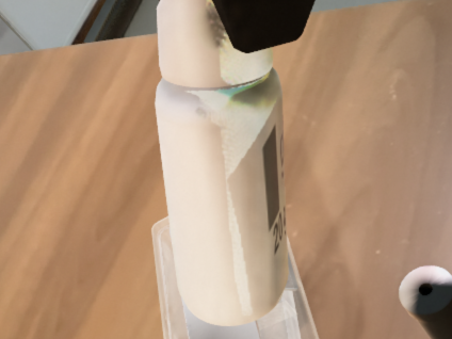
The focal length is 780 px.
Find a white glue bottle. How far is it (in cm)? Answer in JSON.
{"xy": [232, 188], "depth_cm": 15.9}
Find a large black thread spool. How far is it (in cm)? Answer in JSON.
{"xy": [421, 294], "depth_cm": 28.3}
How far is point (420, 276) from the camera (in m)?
0.29
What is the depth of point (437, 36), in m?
0.44
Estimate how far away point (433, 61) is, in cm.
43.1
